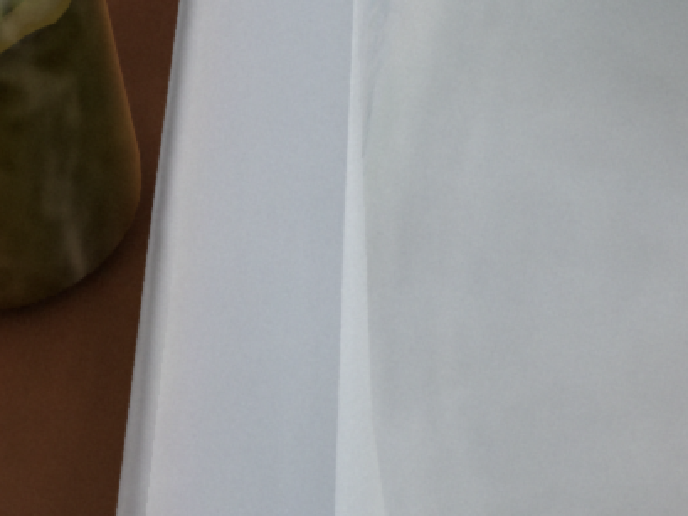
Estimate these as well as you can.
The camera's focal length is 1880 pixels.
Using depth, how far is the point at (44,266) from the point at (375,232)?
269 millimeters.
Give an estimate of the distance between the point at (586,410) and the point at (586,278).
37 millimeters.
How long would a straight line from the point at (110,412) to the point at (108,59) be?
94 millimeters.
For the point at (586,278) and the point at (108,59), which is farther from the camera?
The point at (108,59).
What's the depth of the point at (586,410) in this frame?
306 millimeters.
